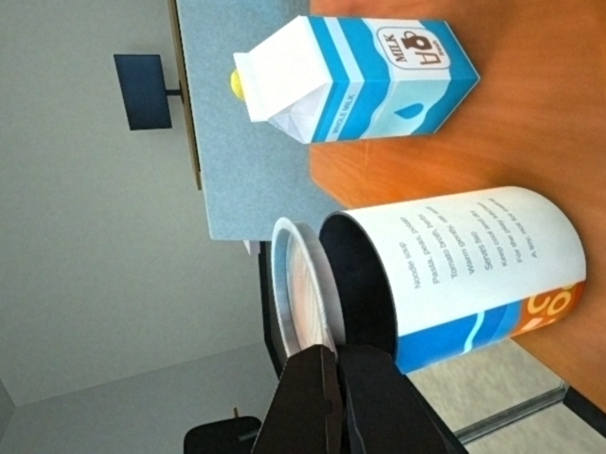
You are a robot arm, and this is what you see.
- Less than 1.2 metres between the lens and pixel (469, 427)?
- yes
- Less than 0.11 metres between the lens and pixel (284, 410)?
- yes
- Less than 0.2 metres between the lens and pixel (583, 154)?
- yes
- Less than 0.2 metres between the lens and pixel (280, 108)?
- yes
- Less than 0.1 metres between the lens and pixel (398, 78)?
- no
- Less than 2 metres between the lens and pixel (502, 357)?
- yes
